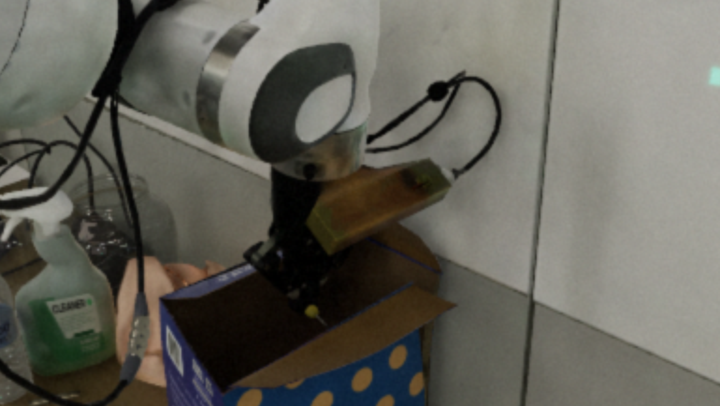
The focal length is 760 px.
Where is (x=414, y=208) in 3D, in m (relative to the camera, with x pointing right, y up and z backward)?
(0.046, -0.004, -0.639)

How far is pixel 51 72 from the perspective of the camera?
12.28 inches

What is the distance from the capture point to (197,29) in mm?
521

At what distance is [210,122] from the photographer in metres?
0.52

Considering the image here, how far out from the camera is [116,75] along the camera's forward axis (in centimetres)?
48.9

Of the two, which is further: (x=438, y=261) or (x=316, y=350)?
(x=438, y=261)

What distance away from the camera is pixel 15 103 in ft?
1.02

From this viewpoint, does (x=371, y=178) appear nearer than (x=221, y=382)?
Yes

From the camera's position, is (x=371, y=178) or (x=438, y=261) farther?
(x=438, y=261)

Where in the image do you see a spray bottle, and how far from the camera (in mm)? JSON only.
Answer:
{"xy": [73, 307], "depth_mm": 999}

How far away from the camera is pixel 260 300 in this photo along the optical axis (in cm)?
88.0

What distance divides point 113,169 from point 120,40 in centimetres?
85.2

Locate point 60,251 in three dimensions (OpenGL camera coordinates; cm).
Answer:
(-38.1, -6.1, -97.4)

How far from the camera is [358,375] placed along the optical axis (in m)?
0.77

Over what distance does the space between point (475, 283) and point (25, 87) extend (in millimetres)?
590

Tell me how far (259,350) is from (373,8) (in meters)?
0.48

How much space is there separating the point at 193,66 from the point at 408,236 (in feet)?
1.21

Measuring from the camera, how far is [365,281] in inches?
35.70
